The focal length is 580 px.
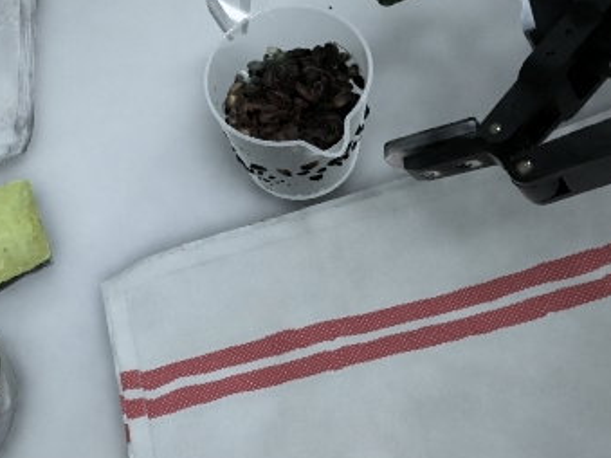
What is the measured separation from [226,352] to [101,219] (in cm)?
11.8

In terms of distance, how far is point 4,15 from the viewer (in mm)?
401

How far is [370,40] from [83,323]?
0.837 ft

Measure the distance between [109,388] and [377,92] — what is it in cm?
23.9

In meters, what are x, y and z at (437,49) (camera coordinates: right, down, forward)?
(0.081, -0.115, 0.381)

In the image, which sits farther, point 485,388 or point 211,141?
point 211,141

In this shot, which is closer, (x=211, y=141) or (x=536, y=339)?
(x=536, y=339)

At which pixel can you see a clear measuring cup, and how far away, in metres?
[285, 33], 0.314 metres

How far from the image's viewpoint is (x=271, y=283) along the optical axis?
0.323 m

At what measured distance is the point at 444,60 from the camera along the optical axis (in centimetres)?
37.8

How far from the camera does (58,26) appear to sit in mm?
414

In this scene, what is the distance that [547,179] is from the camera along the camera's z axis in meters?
0.210

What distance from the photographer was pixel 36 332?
33.3 cm

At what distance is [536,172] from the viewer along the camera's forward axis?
21.0 centimetres

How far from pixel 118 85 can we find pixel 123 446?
23.4cm

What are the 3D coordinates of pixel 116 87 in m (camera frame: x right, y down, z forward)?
(-0.134, -0.100, 0.390)

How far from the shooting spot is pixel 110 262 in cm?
34.5

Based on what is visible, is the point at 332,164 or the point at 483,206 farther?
the point at 483,206
